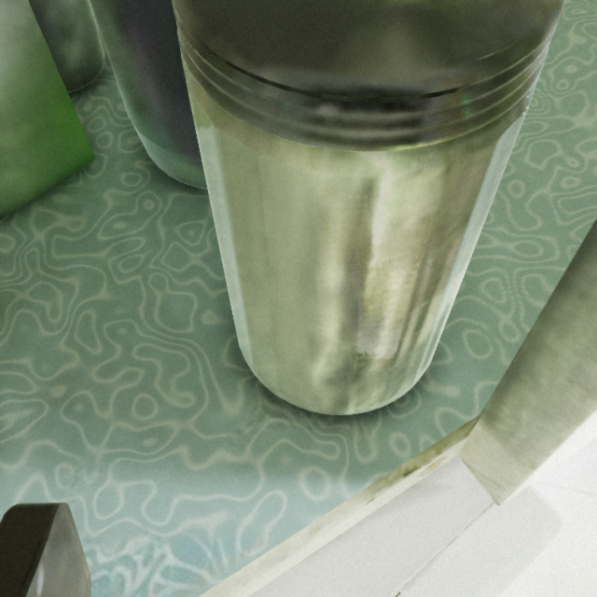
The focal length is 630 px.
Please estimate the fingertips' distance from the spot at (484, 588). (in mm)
205 millimeters away.

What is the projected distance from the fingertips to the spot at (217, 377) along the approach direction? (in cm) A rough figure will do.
About 10 centimeters, forward only.

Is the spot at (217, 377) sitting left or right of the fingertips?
Pretty sure it's left.

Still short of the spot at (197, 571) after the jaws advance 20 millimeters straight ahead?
yep

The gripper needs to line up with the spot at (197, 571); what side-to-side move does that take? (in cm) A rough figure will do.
It's 4 centimeters to the left.

